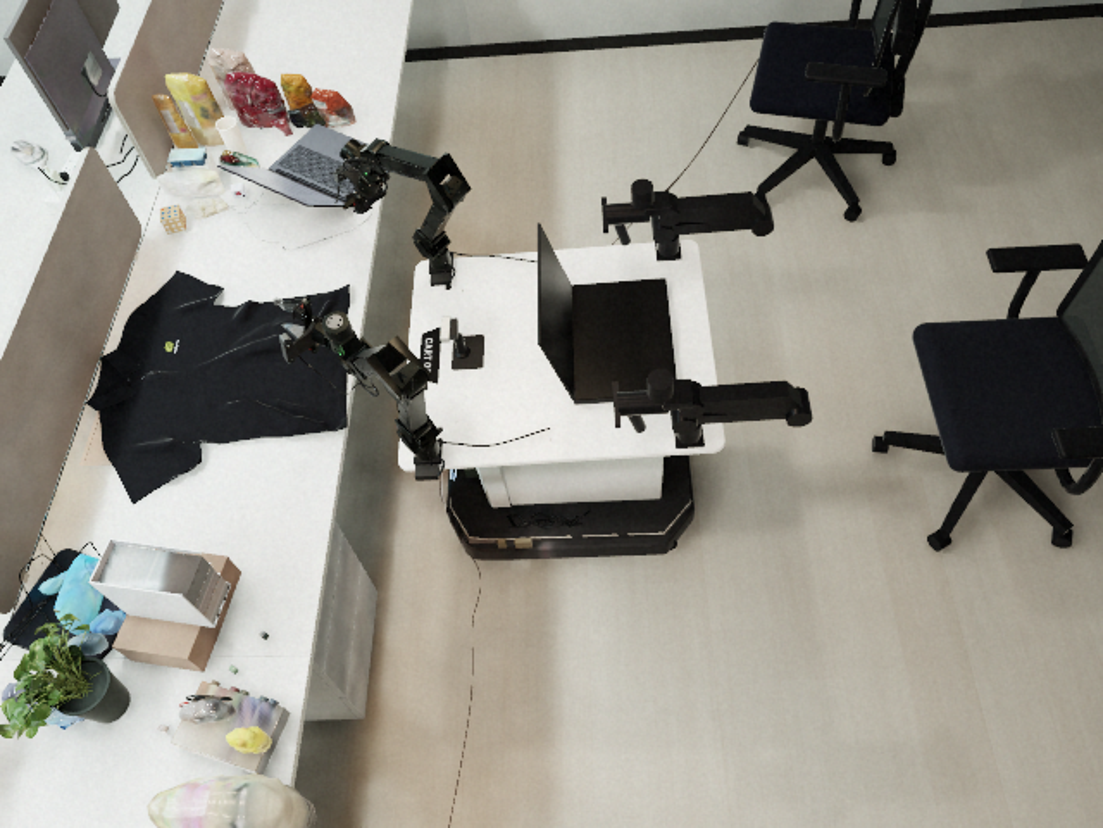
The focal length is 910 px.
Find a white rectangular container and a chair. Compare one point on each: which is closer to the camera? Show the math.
White rectangular container: pixel (192, 578), depth ≈ 183.1 cm
Chair: pixel (838, 73), depth ≈ 302.2 cm
Depths: 183.1 < 302.2
Answer: white rectangular container
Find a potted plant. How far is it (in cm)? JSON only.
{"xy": [74, 678], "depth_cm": 183.4}
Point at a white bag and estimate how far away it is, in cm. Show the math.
Location: (205, 183)
Edge pixels: (158, 182), (222, 182)
Span in the image = 222 - 158 = 64 px
Physical span ≈ 19.9 cm
Distance = focal length × physical span / span in the image = 910 × 19.9 / 64 = 283.0 cm
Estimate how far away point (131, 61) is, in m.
2.67
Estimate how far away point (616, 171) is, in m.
3.83
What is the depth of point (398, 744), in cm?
260.2
